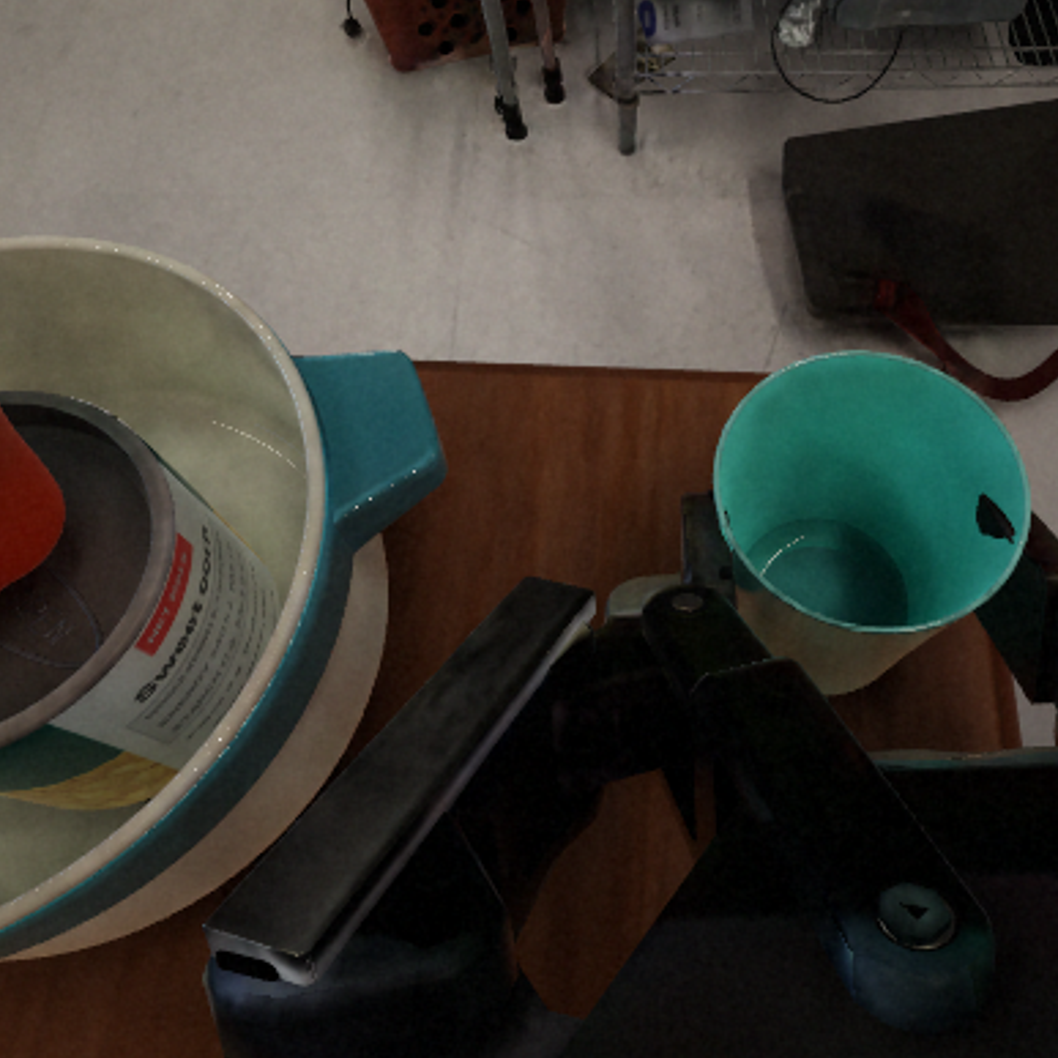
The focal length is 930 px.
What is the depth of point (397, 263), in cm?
119.9
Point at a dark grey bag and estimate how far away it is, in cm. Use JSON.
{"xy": [911, 247], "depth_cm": 100.8}
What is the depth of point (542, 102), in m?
1.332
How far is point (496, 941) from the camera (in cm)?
7.6
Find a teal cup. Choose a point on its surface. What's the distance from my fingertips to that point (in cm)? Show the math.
Where the fingertips would meet: pixel (843, 530), depth ≈ 17.1 cm
Teal cup: pixel (870, 466), depth ≈ 18.3 cm
Ahead = object depth − fingertip depth = 18.3 − 17.1 = 1.2 cm
Right of the fingertips ≈ 0.8 cm
Down from the fingertips ≈ -1.2 cm
Straight-line distance = √(ahead² + right² + down²) = √(1.2² + 0.8² + (-1.2)²) = 1.9 cm
